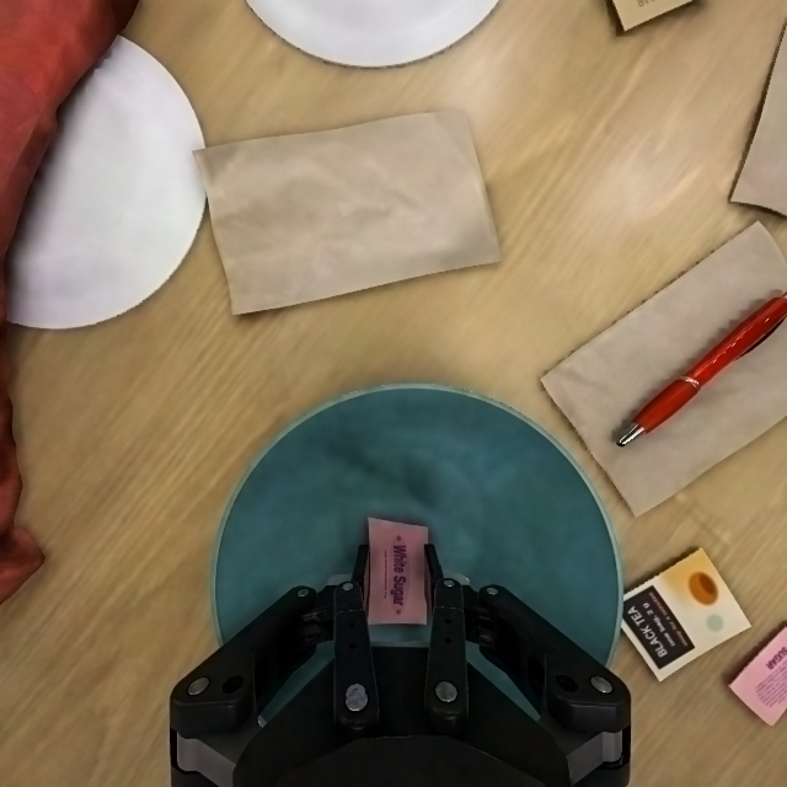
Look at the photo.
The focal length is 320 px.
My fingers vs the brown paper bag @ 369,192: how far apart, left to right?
Left 1.7 cm.
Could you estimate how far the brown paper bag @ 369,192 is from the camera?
Approximately 19.6 cm.
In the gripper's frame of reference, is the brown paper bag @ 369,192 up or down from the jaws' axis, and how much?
Up 22.4 cm.
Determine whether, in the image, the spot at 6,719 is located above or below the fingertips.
Below.
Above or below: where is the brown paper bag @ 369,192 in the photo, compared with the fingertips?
Above.
